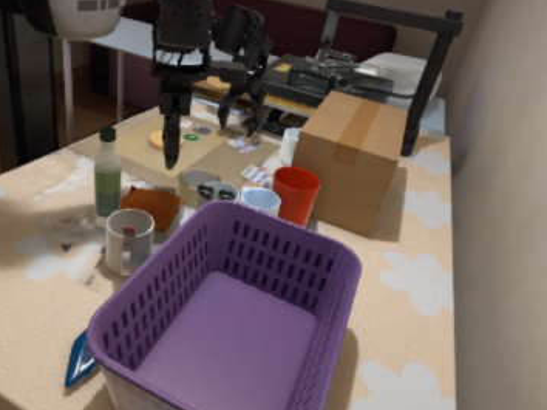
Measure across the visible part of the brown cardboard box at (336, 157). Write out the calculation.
Real span ≈ 19.7 cm
Edge pixels: (296, 144), (392, 176)
Span in pixels = √((392 - 296)² + (176 - 144)²) = 101 px
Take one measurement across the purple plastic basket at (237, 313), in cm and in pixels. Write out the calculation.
Real span ≈ 26.8 cm
Edge pixels: (108, 299), (336, 361)
Span in pixels = √((336 - 108)² + (361 - 299)²) = 236 px
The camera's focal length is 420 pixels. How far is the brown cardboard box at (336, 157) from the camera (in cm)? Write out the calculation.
Depth = focal length · real span / span in pixels = 420 · 19.7 / 101 = 81.9 cm
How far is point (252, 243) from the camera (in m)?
0.708
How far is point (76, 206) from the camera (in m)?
0.861
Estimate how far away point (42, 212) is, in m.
0.829
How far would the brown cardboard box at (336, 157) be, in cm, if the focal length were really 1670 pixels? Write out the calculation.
Depth = focal length · real span / span in pixels = 1670 · 19.7 / 101 = 325.7 cm
